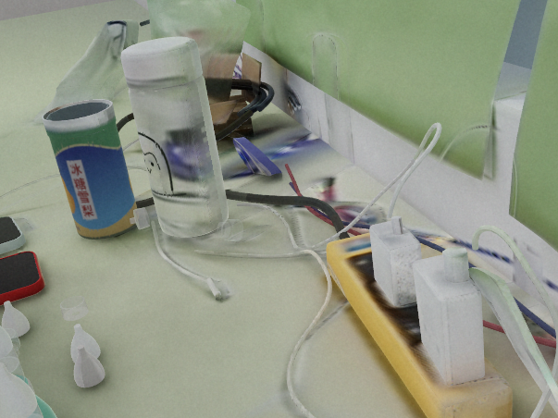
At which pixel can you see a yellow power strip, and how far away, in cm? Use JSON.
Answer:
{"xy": [472, 413], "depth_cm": 35.4}

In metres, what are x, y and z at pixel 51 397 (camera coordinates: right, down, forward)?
(-0.149, 0.124, 0.446)

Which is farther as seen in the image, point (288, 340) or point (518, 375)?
point (288, 340)

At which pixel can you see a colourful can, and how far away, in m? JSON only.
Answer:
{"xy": [90, 193], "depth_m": 0.634}

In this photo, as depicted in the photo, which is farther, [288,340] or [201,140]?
[201,140]

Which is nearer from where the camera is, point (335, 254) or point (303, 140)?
point (335, 254)

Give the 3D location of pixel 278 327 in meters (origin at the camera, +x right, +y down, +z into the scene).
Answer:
(-0.001, 0.084, 0.482)

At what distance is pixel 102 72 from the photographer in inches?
45.29

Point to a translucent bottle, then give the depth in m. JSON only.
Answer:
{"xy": [174, 172], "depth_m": 0.601}

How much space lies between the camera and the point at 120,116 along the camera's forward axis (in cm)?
105.0

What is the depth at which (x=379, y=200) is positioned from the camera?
0.651m

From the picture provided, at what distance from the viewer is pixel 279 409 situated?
0.406 m

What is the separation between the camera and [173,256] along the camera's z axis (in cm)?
60.3

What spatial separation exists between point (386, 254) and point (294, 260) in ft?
0.507

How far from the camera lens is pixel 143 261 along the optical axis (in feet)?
1.978

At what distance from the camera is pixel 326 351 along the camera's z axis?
0.450m

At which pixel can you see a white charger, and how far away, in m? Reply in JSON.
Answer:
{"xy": [444, 323], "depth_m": 0.344}

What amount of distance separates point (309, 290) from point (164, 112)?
7.72 inches

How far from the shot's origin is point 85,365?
0.446 metres

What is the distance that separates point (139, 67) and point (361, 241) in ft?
0.760

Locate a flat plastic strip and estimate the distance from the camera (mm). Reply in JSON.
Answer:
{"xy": [496, 287], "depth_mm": 322}

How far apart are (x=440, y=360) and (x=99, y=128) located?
38.8cm
